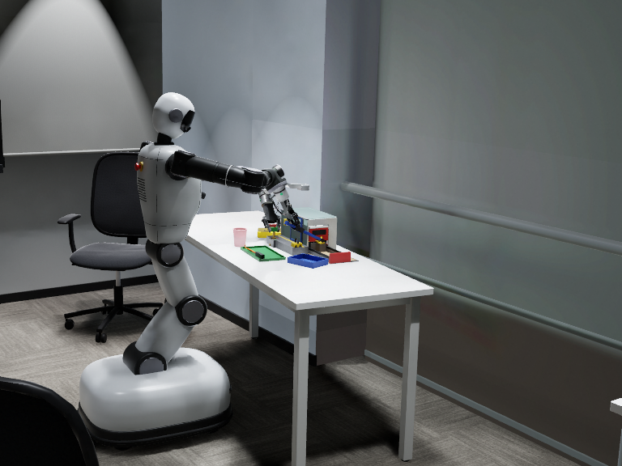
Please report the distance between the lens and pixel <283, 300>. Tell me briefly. Roughly 319 centimeters from the viewpoint.
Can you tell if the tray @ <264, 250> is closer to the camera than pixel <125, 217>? yes
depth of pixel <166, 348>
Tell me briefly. 367 centimeters, roughly.
